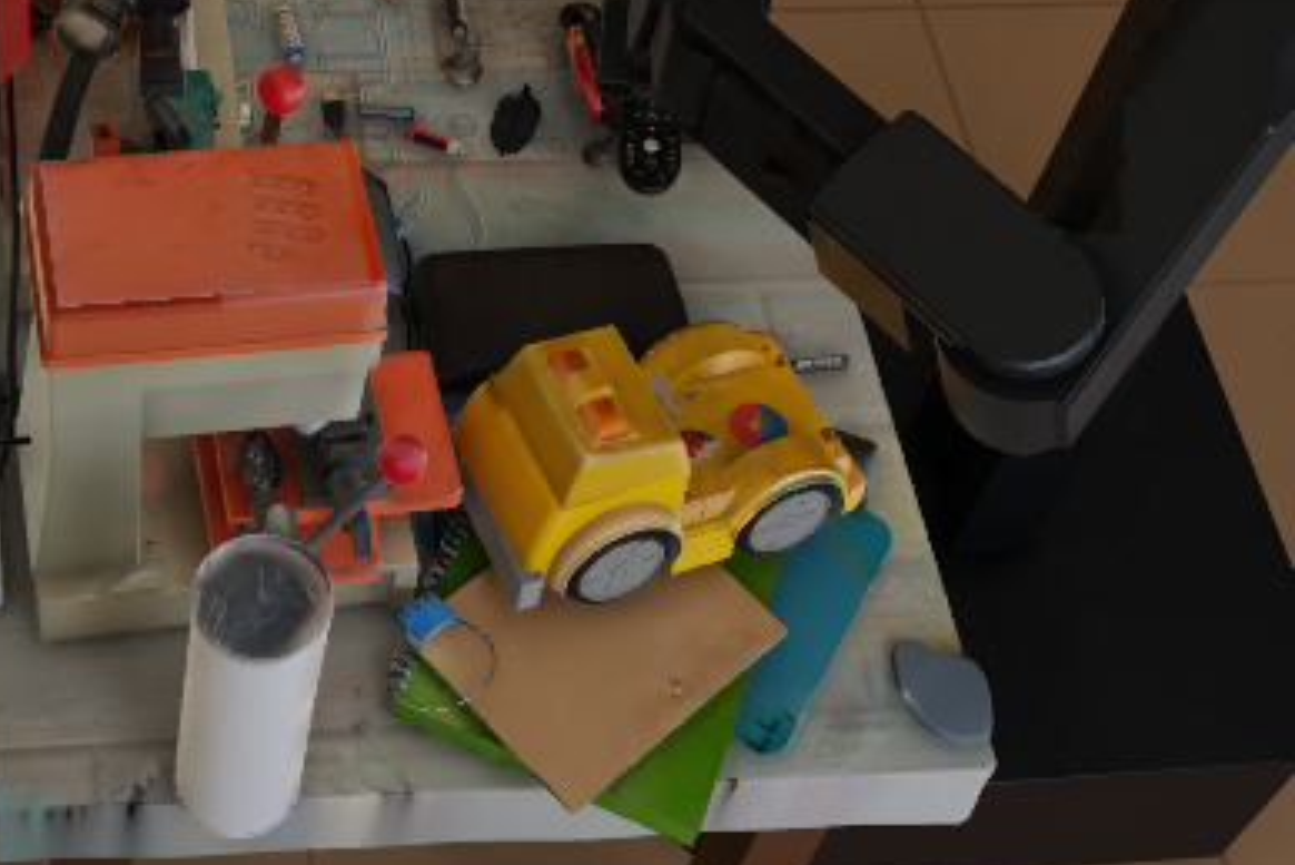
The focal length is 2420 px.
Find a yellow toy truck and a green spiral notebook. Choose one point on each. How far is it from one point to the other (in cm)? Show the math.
Yellow toy truck: at (549, 432), depth ≈ 148.3 cm
Green spiral notebook: at (685, 759), depth ≈ 148.9 cm
Difference across the image ≈ 21.9 cm
Depth difference = 148.9 − 148.3 = 0.6 cm
Total distance = √(difference across the image² + depth difference²) = √(21.9² + 0.6²) = 21.9 cm
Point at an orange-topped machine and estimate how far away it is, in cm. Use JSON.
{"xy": [118, 522], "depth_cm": 146.3}
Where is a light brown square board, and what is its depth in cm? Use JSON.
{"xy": [569, 656], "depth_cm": 151.3}
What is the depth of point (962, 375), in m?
1.286
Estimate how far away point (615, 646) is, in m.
1.521
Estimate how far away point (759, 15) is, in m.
1.428
